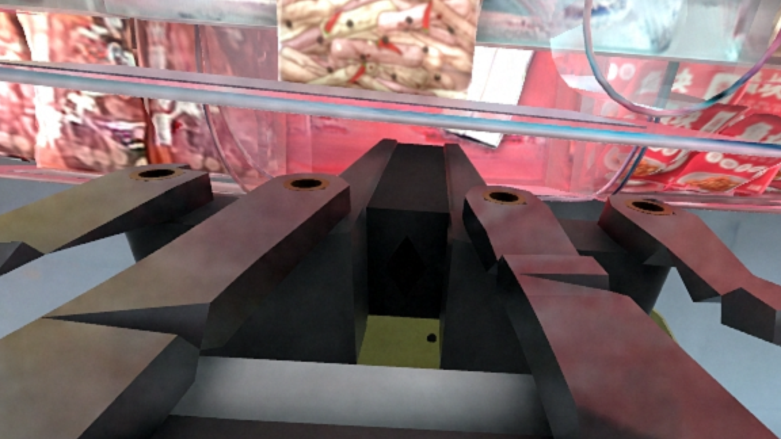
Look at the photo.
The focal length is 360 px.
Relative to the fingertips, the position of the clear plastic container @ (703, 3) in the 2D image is higher.
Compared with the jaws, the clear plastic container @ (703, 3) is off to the right.
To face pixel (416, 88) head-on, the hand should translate 0.003 m left and 0.022 m up.
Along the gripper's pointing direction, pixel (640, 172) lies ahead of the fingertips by 0.205 m.
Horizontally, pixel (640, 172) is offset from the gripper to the right.
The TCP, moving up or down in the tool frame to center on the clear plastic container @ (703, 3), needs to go 0.049 m up.
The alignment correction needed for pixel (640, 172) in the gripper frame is 0.182 m right and 0.052 m down.
